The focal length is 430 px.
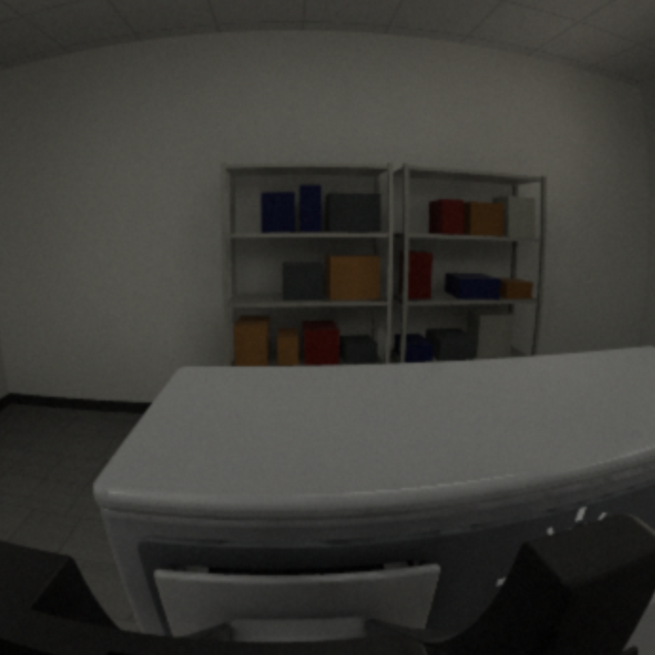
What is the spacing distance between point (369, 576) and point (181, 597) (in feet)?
0.213

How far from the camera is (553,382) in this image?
0.221 metres

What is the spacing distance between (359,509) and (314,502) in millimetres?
15

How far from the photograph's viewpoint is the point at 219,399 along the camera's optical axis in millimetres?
203

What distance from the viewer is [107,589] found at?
4.483 feet

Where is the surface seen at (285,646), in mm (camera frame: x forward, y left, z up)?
(31, 3, -29)

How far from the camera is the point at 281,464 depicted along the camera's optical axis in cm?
14.7

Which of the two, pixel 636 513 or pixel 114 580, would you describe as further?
pixel 114 580

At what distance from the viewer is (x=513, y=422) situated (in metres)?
0.176

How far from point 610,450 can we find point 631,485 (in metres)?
0.026

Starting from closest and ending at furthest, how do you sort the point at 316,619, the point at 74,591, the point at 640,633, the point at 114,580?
1. the point at 74,591
2. the point at 316,619
3. the point at 640,633
4. the point at 114,580

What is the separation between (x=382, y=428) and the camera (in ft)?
0.579

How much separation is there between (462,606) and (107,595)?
5.922 feet

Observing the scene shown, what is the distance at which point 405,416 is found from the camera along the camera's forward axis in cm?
18.7

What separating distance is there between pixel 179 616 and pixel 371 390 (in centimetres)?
14.1

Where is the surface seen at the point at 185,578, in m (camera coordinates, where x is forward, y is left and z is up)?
(0.120, 0.046, -0.084)

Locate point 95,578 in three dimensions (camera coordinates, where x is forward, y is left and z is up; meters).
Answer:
(1.413, 0.960, -1.090)

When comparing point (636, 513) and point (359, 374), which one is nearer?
point (636, 513)

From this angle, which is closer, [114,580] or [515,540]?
[515,540]

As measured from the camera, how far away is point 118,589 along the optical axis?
1.382 meters

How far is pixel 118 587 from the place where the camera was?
1.392 metres

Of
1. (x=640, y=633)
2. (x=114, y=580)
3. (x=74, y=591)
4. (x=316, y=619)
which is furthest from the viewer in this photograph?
(x=114, y=580)

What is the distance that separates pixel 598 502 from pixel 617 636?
125 millimetres
